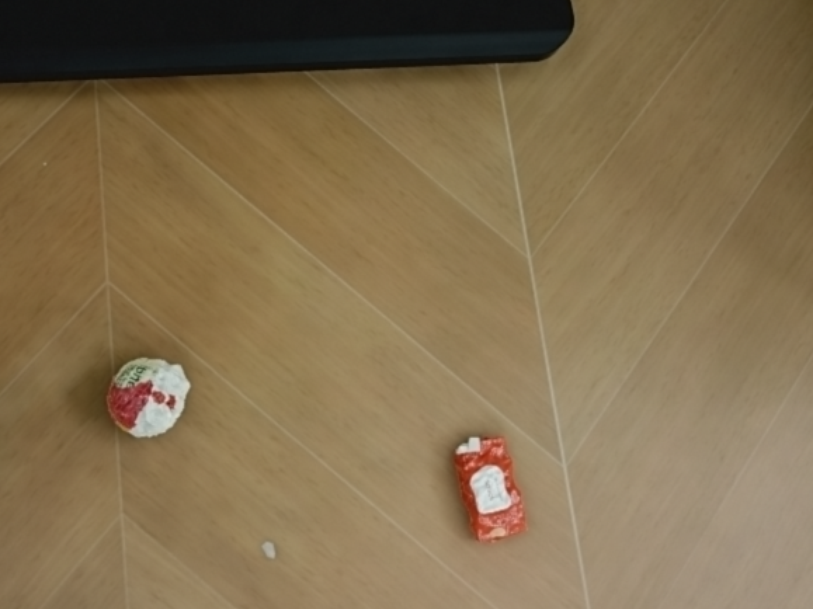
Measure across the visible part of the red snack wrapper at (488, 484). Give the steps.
True size ≈ 8.9 cm
Edge pixels: (477, 438), (502, 538)
Size in pixels = √((502 - 477)² + (538 - 438)²) = 103 px
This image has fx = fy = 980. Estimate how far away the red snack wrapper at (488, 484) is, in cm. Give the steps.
Depth = focal length · true size / size in pixels = 980 · 8.9 / 103 = 84.7 cm
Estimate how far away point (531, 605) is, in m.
0.861
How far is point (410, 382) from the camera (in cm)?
89.2
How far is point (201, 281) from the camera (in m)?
0.878
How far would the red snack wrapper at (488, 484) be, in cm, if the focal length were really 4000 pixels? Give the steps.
Depth = focal length · true size / size in pixels = 4000 · 8.9 / 103 = 345.6 cm
